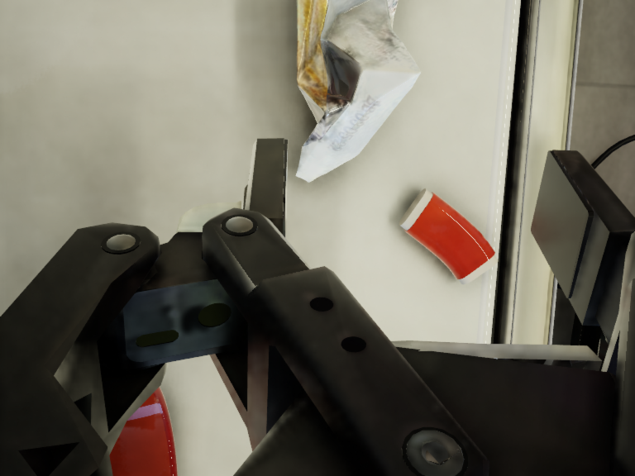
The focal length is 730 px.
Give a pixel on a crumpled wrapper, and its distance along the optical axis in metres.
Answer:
[374,63], 0.200 metres

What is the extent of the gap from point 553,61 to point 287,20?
0.399 feet

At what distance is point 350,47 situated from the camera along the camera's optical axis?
0.677 ft

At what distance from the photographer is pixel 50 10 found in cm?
23.3

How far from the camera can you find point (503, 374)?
0.096m

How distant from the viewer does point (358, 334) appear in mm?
89

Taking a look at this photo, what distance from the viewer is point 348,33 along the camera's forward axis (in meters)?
0.209

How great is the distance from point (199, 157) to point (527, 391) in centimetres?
16.8

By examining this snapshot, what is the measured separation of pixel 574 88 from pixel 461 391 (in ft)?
0.768

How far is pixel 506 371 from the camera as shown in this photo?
0.097 metres

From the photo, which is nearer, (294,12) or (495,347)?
(495,347)

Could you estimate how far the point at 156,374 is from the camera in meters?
0.122

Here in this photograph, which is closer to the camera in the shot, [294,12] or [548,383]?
[548,383]

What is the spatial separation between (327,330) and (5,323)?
4.2 cm

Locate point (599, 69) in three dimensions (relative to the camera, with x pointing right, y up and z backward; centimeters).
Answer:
(42.6, 25.4, -110.9)

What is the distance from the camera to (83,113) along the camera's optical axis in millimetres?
237

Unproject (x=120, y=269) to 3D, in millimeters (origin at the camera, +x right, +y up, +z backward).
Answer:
(-29, -5, -108)

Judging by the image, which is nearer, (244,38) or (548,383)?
(548,383)
